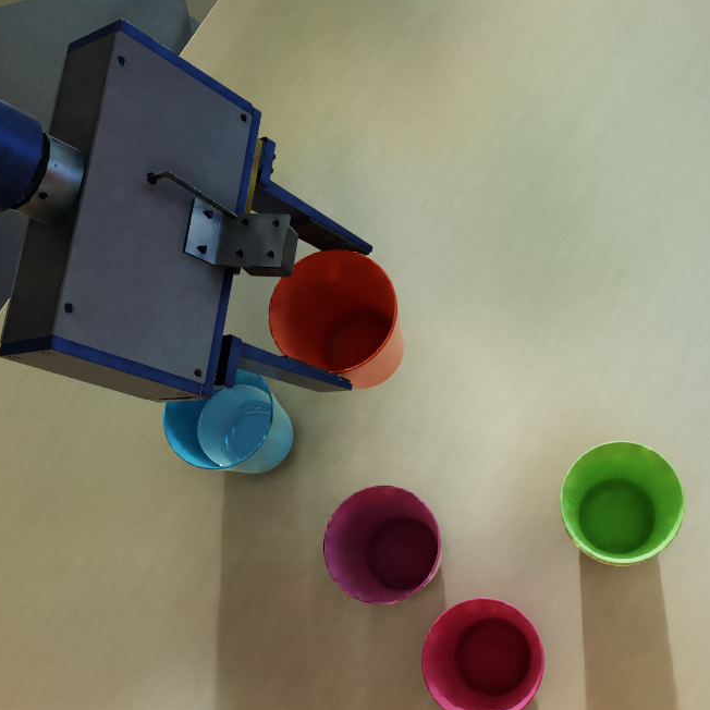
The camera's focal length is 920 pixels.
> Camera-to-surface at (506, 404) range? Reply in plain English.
68.7 centimeters or so.
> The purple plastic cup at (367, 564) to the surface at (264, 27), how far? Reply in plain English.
About 46.8 centimeters.
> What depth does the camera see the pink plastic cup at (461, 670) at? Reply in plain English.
63.2 centimeters, roughly.
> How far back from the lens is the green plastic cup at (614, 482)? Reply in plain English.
Somewhere near 63.0 centimeters.
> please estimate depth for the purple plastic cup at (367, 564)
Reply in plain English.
66.5 centimeters or so.
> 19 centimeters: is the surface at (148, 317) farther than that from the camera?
yes
